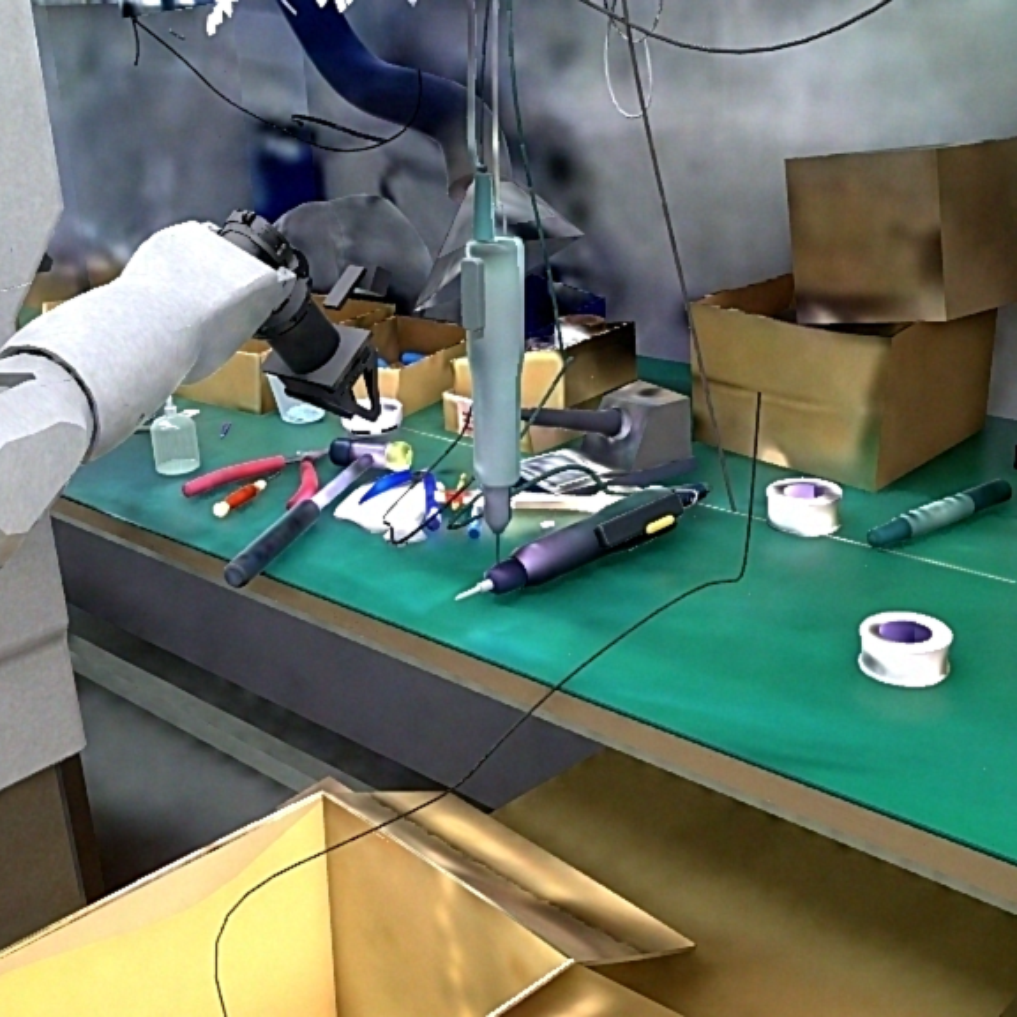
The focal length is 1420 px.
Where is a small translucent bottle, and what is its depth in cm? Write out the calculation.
Position in the image: (173, 449)
Opposite edges: (171, 416), (179, 474)
Size in the image = sqrt((179 - 171)^2 + (474 - 416)^2) = 59 px
Actual size: about 5.9 cm
Distance = focal length * actual size / size in the image = 1420 * 5.9 / 59 = 142.0 cm
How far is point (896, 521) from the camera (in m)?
1.146
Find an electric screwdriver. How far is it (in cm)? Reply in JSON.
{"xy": [583, 548], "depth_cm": 113.7}
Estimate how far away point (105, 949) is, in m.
1.093
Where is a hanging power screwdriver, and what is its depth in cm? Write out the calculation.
Position in the image: (498, 433)
Opposite edges: (461, 283), (524, 283)
Size in the image = 524 - 461 = 63 px
Actual size: about 4.5 cm
Distance = focal length * actual size / size in the image = 1420 * 4.5 / 63 = 101.4 cm
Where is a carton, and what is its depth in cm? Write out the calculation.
Position in the image: (926, 244)
Opposite edges: (900, 148), (914, 321)
Size in the image = sqrt((914 - 900)^2 + (321 - 148)^2) = 174 px
Actual size: about 14.8 cm
Distance = focal length * actual size / size in the image = 1420 * 14.8 / 174 = 120.8 cm
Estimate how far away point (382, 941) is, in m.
1.180
